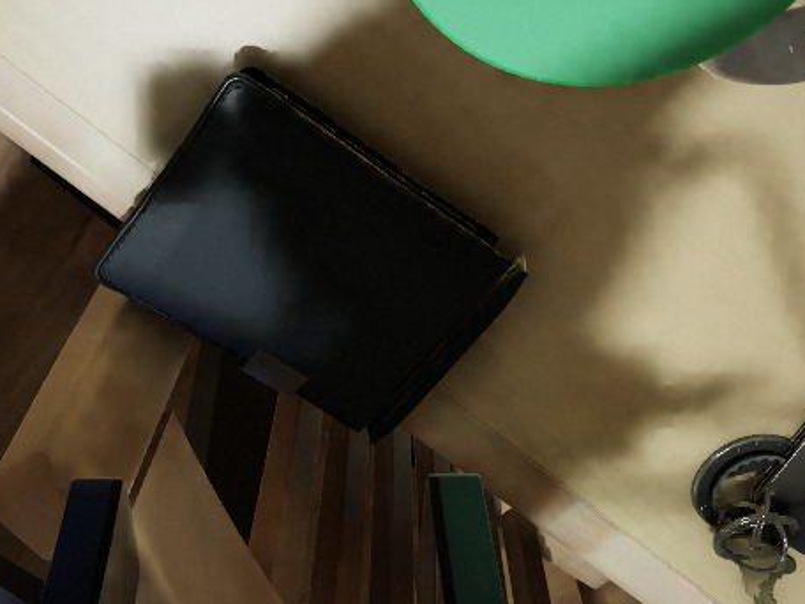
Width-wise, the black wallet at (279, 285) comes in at 11.5 centimeters.
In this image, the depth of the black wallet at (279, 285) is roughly 29.2 centimeters.
